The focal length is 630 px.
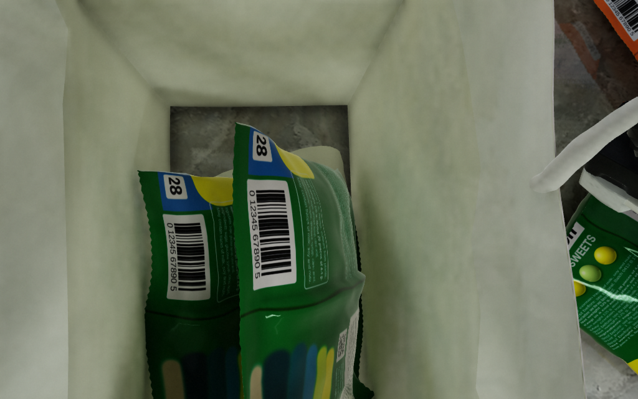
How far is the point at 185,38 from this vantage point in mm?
236

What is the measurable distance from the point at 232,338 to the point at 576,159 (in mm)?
195

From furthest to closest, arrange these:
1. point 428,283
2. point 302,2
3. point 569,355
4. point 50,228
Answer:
point 428,283, point 302,2, point 50,228, point 569,355

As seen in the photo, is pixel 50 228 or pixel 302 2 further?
pixel 302 2

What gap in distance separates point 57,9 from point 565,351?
145mm

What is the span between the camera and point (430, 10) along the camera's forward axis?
18.9 cm

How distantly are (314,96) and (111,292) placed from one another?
0.615 ft

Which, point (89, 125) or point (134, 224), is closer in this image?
point (89, 125)

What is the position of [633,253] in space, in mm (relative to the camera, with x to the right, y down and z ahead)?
(181, 31, 361)

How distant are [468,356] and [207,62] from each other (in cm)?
16.5

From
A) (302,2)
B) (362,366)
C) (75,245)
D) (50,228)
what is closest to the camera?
(50,228)

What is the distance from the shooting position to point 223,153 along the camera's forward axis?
377 mm

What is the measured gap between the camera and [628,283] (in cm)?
36.1

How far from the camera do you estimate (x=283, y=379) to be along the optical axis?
0.698ft

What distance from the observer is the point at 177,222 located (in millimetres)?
256

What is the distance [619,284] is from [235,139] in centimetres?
26.8

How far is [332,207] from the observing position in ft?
0.810

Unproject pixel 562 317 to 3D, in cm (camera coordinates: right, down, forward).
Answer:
(4.7, 2.3, 12.1)

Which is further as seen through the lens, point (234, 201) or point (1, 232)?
point (234, 201)

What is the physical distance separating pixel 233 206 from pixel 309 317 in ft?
0.170

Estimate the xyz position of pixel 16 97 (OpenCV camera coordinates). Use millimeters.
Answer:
(-68, -23, 141)

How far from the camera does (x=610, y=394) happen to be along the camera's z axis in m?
0.392

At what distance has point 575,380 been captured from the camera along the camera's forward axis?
116 mm
